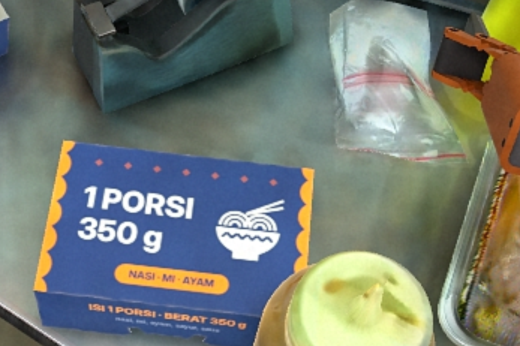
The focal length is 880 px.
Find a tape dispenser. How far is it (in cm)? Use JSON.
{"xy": [245, 18], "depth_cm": 64.5}
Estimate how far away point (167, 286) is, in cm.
56.3
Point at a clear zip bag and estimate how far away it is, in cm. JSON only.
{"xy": [382, 86], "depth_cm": 67.4}
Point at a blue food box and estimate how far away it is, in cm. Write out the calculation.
Location: (140, 213)
Opposite edges: (45, 232), (306, 262)
Size in the image = √((306 - 45)² + (262 - 232)²) = 263 px
Actual size ≈ 17.2 cm
Distance = focal length · actual size / size in the image = 880 · 17.2 / 263 = 57.6 cm
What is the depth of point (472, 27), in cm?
58.1
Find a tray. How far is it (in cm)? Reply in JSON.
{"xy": [448, 306], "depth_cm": 57.2}
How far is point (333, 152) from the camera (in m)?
0.662
